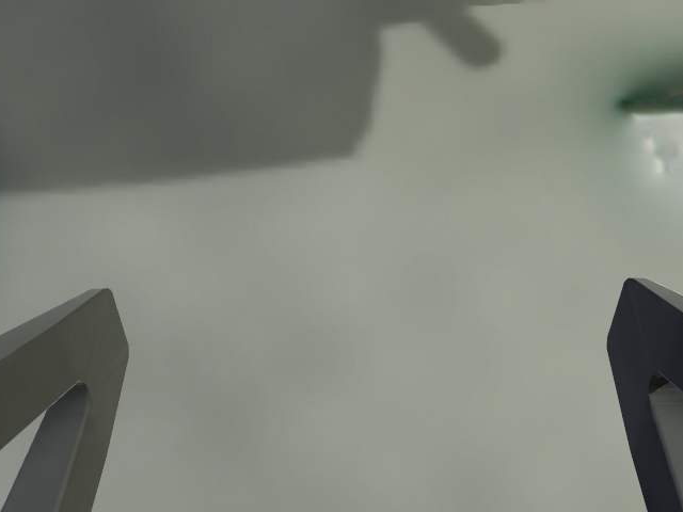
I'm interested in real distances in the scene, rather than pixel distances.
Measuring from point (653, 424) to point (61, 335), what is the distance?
3.12 inches

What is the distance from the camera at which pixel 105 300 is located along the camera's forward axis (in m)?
0.095

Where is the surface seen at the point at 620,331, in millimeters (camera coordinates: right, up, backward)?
(42, -11, -93)

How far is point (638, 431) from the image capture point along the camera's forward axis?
0.087 meters

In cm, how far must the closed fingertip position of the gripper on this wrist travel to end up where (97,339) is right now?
4.0

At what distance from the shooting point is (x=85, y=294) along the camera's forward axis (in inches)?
3.63

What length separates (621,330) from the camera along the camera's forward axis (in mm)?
93

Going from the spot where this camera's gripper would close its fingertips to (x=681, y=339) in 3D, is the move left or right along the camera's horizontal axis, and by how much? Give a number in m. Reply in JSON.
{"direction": "right", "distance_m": 0.038}

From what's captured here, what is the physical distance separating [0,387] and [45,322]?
0.013m

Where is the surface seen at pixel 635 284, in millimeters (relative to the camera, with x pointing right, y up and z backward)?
(42, -4, -88)

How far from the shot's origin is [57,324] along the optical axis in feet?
0.265

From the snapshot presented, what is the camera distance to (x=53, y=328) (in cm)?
8.0

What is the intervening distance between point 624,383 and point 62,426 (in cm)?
8.1

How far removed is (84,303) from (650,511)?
0.275 ft

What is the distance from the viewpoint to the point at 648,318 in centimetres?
8.4

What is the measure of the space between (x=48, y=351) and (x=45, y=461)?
0.059 ft

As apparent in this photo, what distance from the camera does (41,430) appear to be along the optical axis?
88mm

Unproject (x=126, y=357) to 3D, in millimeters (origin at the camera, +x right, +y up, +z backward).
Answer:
(-35, -17, -103)

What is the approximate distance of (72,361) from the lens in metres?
0.084

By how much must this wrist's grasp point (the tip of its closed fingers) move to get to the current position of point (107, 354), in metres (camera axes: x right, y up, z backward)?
(-0.039, -0.006, 0.002)

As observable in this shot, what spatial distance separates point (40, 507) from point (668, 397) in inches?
3.35
